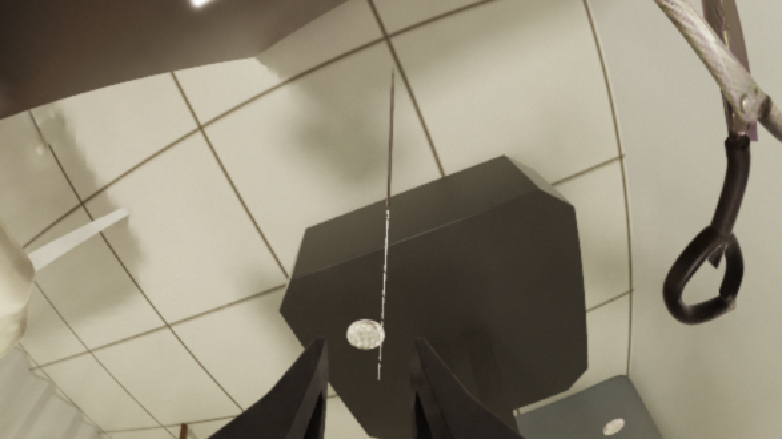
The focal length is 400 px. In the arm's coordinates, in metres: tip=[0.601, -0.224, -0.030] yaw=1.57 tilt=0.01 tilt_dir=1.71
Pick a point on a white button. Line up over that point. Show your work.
White button: pixel (367, 335)
Where the gripper would land: (369, 333)
Gap right in the image ≈ -0.001 m
Gap up in the image ≈ -0.001 m
Image right, in the arm's axes = (cos(yaw), sin(yaw)) = (cos(1.57), sin(1.57)) = (0.001, 1.000)
Image up, in the arm's axes = (-sin(yaw), cos(yaw)) = (-1.000, 0.001)
Move = gap right × image right + gap up × image up = -0.001 × (0.001, 1.000) + (-0.001) × (-1.000, 0.001) = (0.001, -0.001) m
New position = tip + move = (0.601, -0.224) + (0.001, -0.001) = (0.602, -0.225) m
Distance to move = √(0.001² + (-0.001)²) = 0.001 m
Lined up already (within 0.02 m)? 0.001 < 0.02, so yes
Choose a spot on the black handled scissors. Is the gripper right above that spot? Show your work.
Black handled scissors: pixel (732, 75)
Where the gripper would land: (369, 333)
Gap right in the image ≈ 0.104 m
Gap up in the image ≈ 0.087 m
Image right, in the arm's axes = (cos(yaw), sin(yaw)) = (cos(1.57), sin(1.57)) = (0.001, 1.000)
Image up, in the arm's axes = (-sin(yaw), cos(yaw)) = (-1.000, 0.001)
Move = gap right × image right + gap up × image up = 0.104 × (0.001, 1.000) + 0.087 × (-1.000, 0.001) = (-0.087, 0.104) m
New position = tip + move = (0.601, -0.224) + (-0.087, 0.104) = (0.514, -0.120) m
Distance to move = √((-0.087)² + 0.104²) = 0.136 m
Lined up (within 0.02 m)? 0.136 ≥ 0.02, so no
